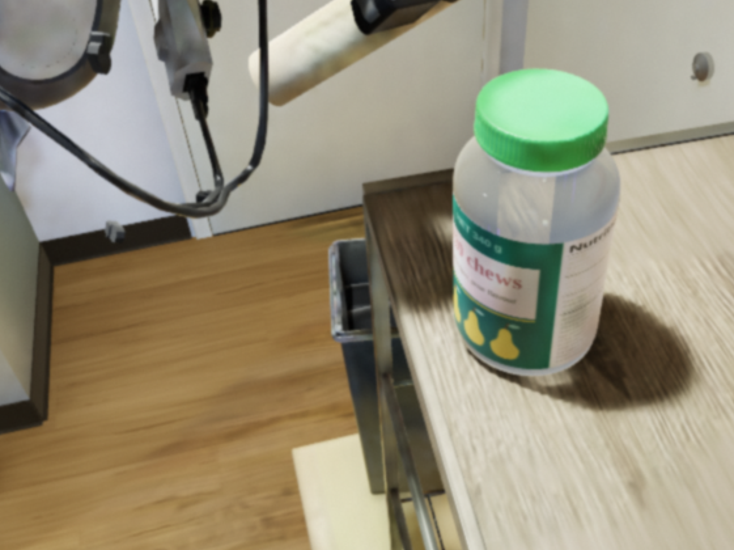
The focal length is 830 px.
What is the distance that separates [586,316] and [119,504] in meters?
1.768

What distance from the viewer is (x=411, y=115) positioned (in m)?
2.488

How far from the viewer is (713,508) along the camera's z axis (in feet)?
1.369

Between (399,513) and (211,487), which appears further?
(211,487)

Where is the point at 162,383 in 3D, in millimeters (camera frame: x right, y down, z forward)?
(-550, 291, 2230)

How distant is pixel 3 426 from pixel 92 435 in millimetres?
236

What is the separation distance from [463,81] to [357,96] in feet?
1.042

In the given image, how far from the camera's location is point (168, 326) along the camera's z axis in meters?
2.371

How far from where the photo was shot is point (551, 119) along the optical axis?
381 mm

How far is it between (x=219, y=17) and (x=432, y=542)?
40.5cm

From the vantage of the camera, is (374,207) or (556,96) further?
(374,207)

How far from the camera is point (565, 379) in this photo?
47.6 cm

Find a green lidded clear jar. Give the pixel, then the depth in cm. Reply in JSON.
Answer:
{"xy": [513, 216], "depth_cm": 39.4}

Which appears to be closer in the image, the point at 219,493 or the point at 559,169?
the point at 559,169

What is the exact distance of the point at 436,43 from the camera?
233.7 centimetres

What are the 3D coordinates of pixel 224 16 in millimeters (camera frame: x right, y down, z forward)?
(-367, -665, 2133)

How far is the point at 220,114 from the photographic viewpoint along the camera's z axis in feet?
7.649

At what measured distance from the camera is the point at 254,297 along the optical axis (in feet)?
7.972
